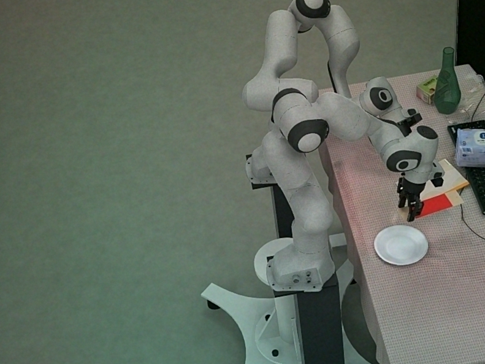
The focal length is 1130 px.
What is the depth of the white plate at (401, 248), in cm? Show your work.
Actual size ≈ 17.7 cm
Opposite edges: (374, 245), (427, 245)
Apparent size = 427 − 374 = 53 px
Depth = focal length × actual size ÷ apparent size = 1130 × 17.7 ÷ 53 = 377.4 cm
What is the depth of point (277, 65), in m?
3.77
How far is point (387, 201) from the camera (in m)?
3.88
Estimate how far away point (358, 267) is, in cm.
378.8
